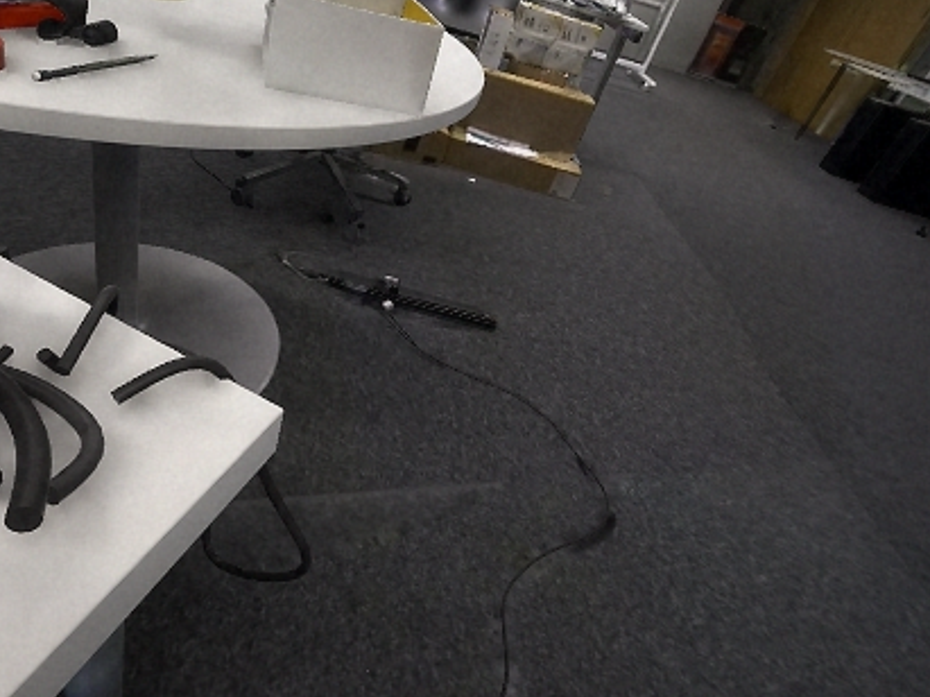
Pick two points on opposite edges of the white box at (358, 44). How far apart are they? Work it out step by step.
Actual size ≈ 18.6 cm
Opposite edges: (265, 22), (436, 63)
Size in pixels = √((436 − 265)² + (63 − 22)²) = 176 px
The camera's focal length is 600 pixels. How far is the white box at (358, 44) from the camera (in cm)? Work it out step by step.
Depth = focal length × actual size / size in pixels = 600 × 18.6 / 176 = 63.4 cm
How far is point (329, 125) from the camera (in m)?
0.60
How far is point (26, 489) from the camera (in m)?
0.16
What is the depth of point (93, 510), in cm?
18.4
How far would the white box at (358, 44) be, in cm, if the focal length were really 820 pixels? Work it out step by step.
Depth = focal length × actual size / size in pixels = 820 × 18.6 / 176 = 86.7 cm
